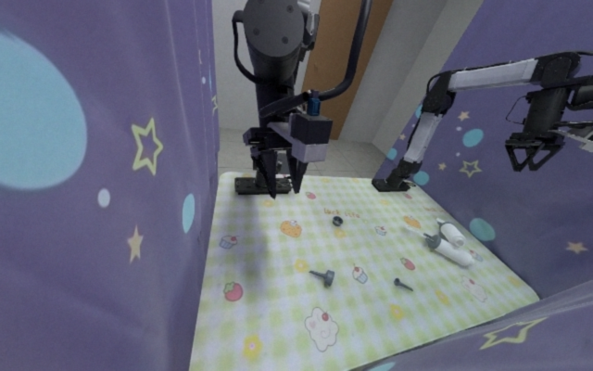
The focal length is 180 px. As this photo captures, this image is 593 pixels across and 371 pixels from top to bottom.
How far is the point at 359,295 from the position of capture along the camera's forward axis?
0.435 m

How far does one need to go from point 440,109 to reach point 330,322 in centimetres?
75.9

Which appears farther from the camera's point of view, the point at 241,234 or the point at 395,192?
the point at 395,192

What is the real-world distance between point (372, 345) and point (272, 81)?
0.515 meters

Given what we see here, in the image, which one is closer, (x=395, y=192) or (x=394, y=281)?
(x=394, y=281)

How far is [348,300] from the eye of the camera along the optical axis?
419 millimetres

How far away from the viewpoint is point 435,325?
42.2 cm

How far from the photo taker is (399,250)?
574mm

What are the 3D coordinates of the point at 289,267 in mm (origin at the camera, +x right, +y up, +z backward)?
(-18, -209, -449)

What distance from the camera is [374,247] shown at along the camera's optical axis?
0.562m

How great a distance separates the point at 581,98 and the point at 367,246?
603mm

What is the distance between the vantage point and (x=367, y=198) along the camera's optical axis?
75.9 centimetres

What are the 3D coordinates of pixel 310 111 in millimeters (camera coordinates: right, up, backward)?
(14, 74, -177)

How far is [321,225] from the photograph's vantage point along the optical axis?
0.579 meters

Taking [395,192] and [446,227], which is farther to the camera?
[395,192]

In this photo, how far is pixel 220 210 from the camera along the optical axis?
1.759ft

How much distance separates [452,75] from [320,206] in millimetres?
621
